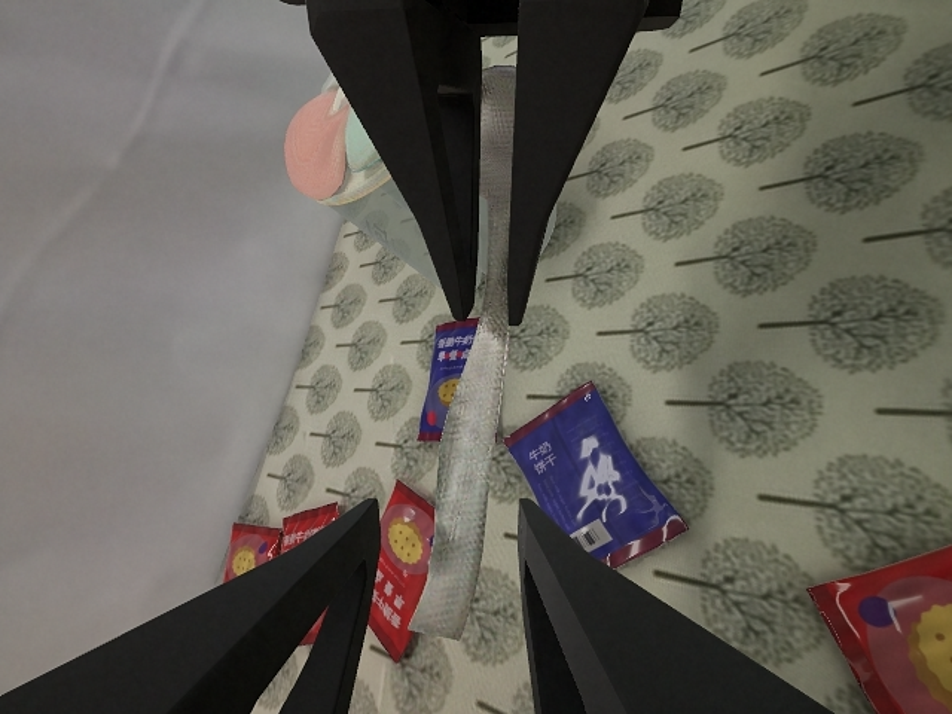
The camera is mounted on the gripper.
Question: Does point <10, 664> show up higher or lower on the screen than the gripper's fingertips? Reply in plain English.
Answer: Point <10, 664> is lower in the photo.

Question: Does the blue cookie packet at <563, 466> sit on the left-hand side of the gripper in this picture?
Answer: no

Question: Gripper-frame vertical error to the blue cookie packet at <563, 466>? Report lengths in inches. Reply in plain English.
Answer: The TCP, moving up or down in the tool frame to center on the blue cookie packet at <563, 466>, needs to go 2.6in down.

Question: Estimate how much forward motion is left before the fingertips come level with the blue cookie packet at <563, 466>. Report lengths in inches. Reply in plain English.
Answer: Along the gripper's pointing direction, the blue cookie packet at <563, 466> lies ahead of the fingertips by 5.1in.

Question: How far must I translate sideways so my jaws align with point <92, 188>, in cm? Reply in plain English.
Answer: Compared with the fingertips, point <92, 188> sits off to the side by 30.6cm left.

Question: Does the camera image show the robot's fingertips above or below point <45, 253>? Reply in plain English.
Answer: The robot's fingertips appear below point <45, 253> in the camera image.

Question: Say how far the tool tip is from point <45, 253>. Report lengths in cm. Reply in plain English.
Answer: The straight-line distance between the gripper tips and point <45, 253> is 40.5cm.

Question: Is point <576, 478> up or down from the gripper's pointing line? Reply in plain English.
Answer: To aim directly at point <576, 478>, the end effector must shift, in its own frame, down.

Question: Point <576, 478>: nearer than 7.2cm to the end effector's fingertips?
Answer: no

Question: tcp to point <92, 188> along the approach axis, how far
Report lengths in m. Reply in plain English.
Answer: Looking down the gripper's axis, the fingertips are behind point <92, 188> by 0.295m.

